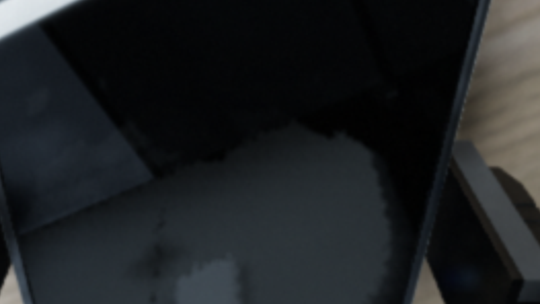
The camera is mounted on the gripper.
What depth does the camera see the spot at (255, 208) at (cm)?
10.5

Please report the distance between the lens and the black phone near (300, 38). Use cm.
8.6

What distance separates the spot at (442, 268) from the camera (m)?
0.108

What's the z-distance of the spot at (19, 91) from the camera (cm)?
8.7

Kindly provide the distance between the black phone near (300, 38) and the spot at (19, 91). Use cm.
4.4

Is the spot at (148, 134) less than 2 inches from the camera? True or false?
False

